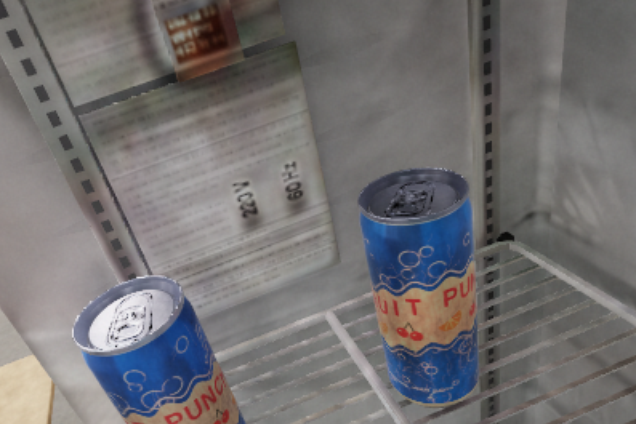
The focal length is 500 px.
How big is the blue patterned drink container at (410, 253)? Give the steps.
Real size ≈ 13.6 cm
Edges: (411, 168), (431, 407)
Size in the image = √((431 − 411)² + (407 − 168)²) = 240 px
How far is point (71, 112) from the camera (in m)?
0.278
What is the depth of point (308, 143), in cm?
32.7
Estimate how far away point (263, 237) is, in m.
0.353
